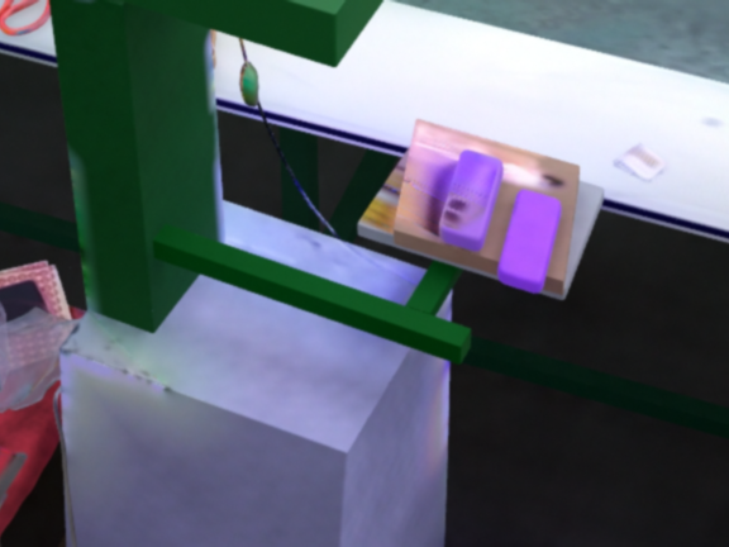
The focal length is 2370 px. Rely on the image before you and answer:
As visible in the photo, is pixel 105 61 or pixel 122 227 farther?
pixel 122 227

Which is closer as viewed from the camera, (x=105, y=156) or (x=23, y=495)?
(x=105, y=156)

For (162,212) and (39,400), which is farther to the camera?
(39,400)

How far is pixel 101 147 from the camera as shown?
257.9 centimetres

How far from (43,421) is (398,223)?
0.562m

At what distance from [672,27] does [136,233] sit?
2.674 ft

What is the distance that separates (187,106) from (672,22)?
743mm

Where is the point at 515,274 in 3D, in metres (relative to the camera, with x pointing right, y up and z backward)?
(0.163, -0.001, -2.554)

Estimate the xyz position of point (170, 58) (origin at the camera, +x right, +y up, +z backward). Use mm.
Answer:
(-210, 232, -2559)

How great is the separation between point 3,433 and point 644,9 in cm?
98.8

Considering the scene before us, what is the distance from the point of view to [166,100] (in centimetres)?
258.5

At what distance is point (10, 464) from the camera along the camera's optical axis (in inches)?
112.60

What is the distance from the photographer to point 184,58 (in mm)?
2592

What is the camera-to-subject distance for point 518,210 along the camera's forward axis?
2.611m

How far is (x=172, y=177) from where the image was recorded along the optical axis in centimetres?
267.1

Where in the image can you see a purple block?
[530, 220]

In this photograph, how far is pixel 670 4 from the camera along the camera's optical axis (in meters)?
3.092

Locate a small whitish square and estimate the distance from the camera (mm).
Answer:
[643,156], 2826 mm

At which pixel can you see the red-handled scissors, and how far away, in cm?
(5, 12), 299.8 cm

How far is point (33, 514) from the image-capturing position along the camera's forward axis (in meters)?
3.150
